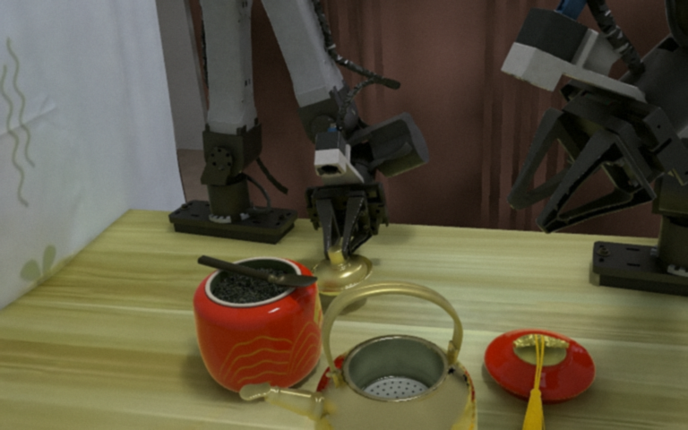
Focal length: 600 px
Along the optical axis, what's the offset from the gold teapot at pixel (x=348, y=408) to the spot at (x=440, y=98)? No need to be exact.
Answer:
55 inches
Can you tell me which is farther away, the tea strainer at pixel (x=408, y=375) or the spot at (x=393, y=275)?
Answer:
the spot at (x=393, y=275)
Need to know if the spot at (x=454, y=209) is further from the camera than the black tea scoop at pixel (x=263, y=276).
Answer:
yes
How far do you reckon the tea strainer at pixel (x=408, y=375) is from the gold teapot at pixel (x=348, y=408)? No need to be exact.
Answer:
3 inches
